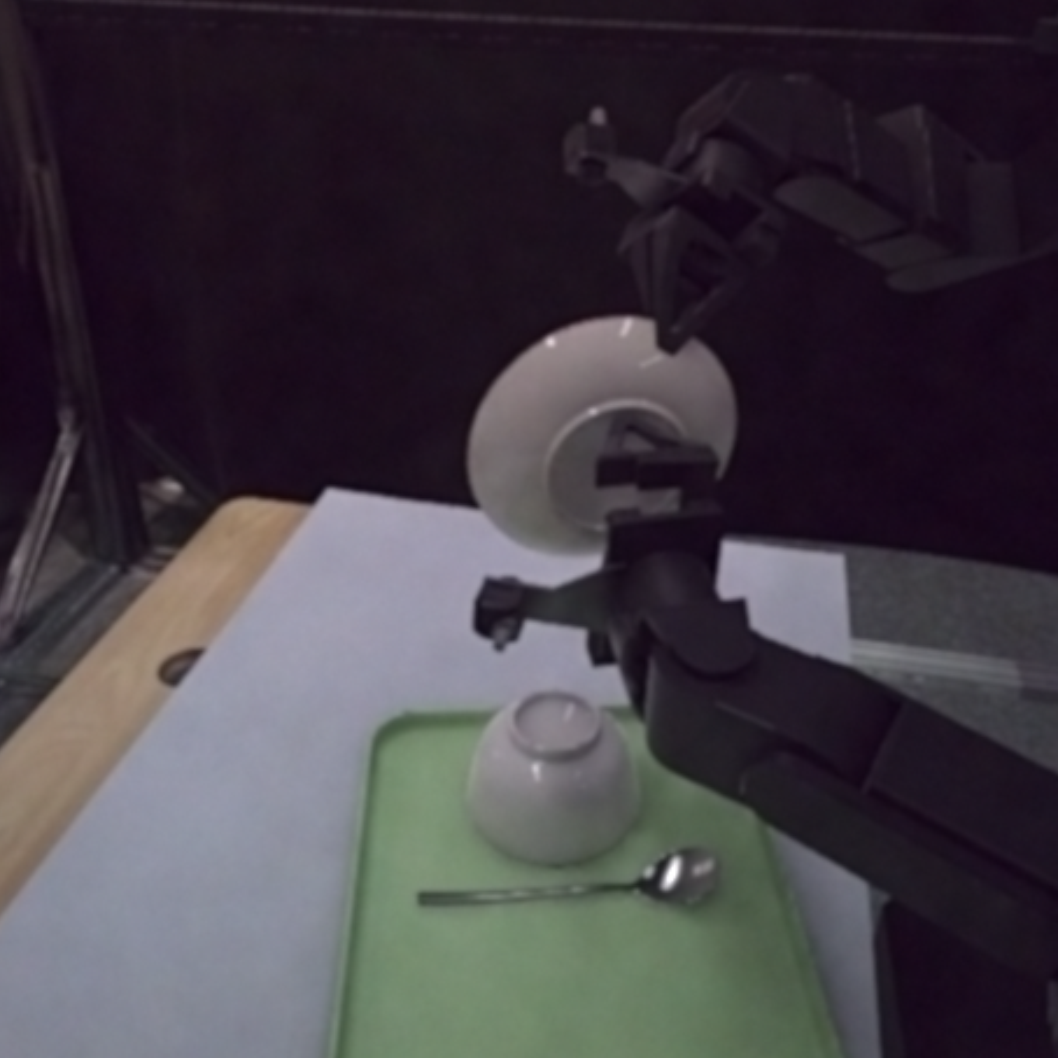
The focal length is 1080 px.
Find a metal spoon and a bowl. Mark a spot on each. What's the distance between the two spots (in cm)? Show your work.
Metal spoon: pixel (669, 882), depth ≈ 66.1 cm
Bowl: pixel (590, 795), depth ≈ 66.5 cm
Offset across the image ≈ 7.1 cm
Depth offset = 66.5 - 66.1 = 0.4 cm
Straight-line distance = sqrt(offset across the image^2 + depth offset^2) = sqrt(7.1^2 + 0.4^2) = 7.1 cm
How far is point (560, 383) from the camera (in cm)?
65.1
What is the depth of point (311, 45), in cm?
176.2
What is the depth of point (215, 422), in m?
2.14
